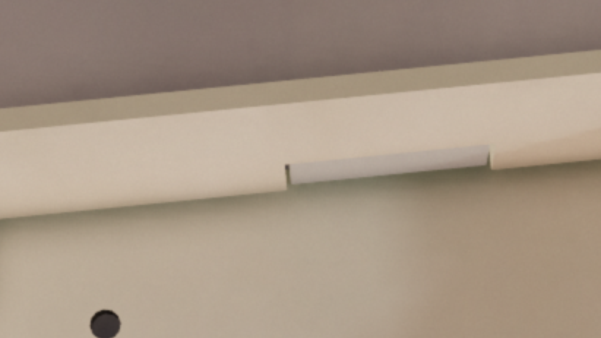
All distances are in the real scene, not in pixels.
* **point-to-point distance the point at (357, 190)–the point at (401, 288):** 11 mm.
* **distance camera to the point at (357, 190):** 376 mm.
* **depth reading for the point at (543, 158):** 374 mm.
* **the point at (448, 256) distance from the point at (261, 249):** 19 mm.
